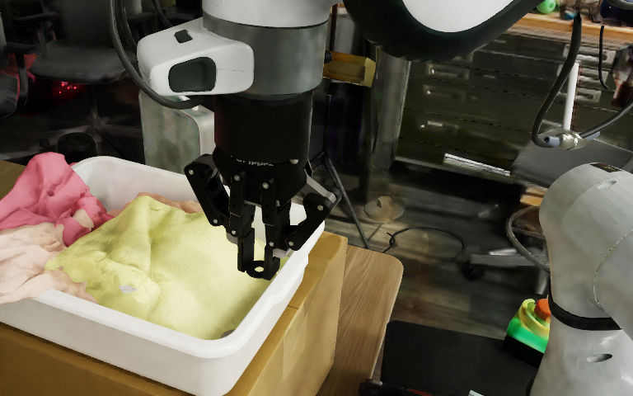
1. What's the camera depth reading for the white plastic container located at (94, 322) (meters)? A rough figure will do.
0.54
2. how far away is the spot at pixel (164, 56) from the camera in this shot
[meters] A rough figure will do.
0.36
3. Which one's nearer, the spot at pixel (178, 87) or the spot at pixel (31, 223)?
spot at pixel (178, 87)
